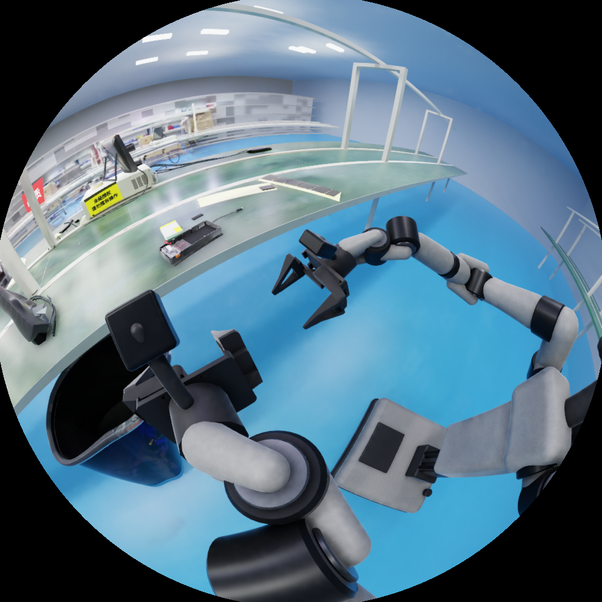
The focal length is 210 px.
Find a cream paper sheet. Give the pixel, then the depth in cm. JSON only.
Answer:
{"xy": [266, 187], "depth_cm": 76.1}

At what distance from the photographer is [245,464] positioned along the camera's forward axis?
0.245 feet

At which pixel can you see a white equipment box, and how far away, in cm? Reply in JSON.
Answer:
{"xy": [126, 190], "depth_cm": 72.7}

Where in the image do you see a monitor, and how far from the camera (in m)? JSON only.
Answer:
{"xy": [120, 160], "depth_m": 0.654}

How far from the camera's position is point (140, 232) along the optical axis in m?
0.547

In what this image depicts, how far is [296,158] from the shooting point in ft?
3.970

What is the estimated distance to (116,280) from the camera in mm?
408

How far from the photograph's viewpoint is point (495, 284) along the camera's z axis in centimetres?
35.0

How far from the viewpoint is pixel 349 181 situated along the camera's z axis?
0.915m

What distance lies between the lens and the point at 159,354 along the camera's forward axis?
109mm

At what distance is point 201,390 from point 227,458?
75 mm

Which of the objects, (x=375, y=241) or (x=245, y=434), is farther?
(x=375, y=241)

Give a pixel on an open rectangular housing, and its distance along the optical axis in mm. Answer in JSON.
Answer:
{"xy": [186, 241], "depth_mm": 501}

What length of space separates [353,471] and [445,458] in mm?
421

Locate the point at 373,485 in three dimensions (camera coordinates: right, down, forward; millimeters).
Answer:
(300, 761, 602)

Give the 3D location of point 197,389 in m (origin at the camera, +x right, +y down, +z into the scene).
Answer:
(-0.081, 0.069, 0.142)

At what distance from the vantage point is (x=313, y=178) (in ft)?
2.935

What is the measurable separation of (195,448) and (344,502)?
0.089m

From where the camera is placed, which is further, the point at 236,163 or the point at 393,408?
the point at 236,163

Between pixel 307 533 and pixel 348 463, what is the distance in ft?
2.857
